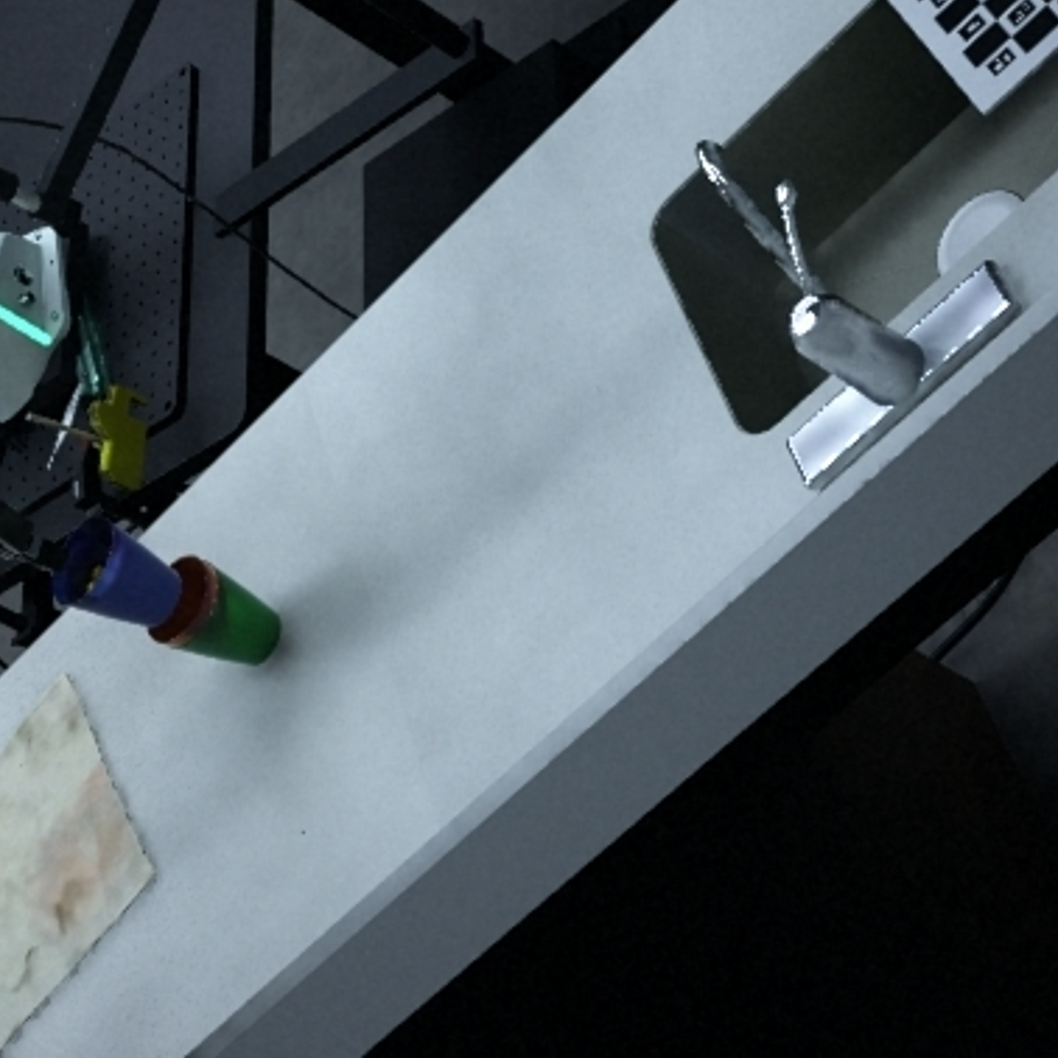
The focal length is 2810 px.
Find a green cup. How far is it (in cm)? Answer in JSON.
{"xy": [230, 622], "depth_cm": 232.0}
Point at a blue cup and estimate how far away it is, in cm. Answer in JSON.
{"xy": [104, 544], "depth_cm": 230.5}
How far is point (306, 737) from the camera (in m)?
2.29
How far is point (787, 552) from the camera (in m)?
1.83
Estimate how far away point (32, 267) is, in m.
2.92
